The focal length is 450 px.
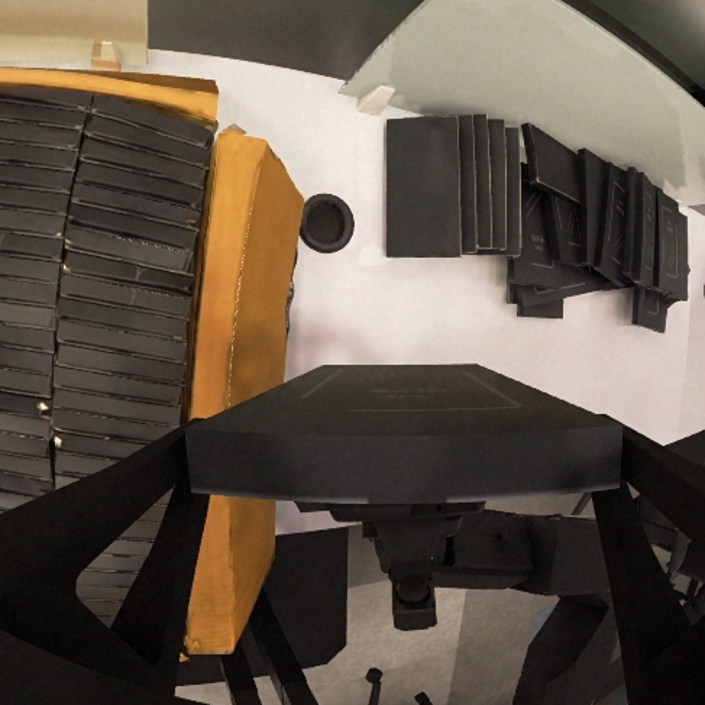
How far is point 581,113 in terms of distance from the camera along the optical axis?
1.557ft

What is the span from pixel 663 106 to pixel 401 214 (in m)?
0.367

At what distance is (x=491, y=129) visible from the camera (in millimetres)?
542

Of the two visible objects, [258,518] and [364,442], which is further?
[258,518]

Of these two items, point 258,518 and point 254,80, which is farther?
point 254,80

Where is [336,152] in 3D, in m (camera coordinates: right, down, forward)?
(-0.022, -0.246, 0.524)

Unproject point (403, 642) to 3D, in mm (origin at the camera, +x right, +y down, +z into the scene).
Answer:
(175, 1139, 1531)

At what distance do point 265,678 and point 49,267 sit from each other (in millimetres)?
1624

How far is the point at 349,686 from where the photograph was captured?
1.462 metres

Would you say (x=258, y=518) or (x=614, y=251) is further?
(x=614, y=251)

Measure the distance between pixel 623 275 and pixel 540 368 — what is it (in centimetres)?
20.6

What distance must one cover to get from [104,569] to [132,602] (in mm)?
259

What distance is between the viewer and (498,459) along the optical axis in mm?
86

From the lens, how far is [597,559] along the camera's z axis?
1.338ft

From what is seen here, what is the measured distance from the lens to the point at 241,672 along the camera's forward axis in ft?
2.292

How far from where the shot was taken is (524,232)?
0.585m

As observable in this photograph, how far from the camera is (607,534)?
0.303 feet
